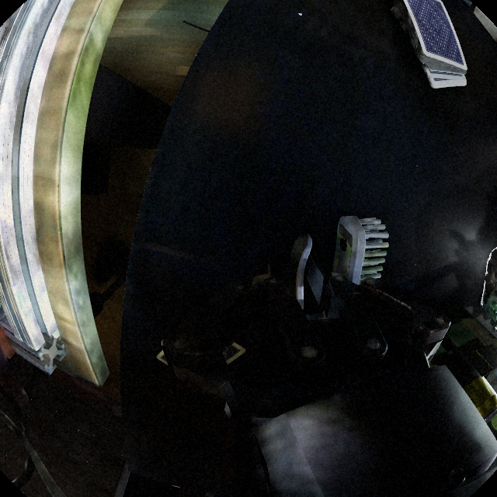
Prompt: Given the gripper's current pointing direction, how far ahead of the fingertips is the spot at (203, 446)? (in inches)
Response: About 0.4 in along the axis.

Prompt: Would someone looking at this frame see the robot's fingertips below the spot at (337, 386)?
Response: No.

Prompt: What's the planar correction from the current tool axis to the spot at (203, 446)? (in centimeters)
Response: Move 12.4 cm left and 41.3 cm down.

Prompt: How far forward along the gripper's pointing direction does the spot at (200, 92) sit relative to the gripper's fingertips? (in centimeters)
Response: Close to 1.8 cm.

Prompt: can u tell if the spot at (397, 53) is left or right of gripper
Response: That's right.

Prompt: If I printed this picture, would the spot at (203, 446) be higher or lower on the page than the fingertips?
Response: The spot at (203, 446) is lower in the picture.

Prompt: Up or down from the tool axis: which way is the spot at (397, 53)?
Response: It's up in the gripper's frame.

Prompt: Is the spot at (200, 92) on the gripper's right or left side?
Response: That's left.

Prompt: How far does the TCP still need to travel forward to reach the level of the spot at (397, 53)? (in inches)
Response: About 0.6 in along the axis.

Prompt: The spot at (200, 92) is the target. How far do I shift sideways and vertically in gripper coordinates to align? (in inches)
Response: Go 2.7 in left and 5.2 in up.

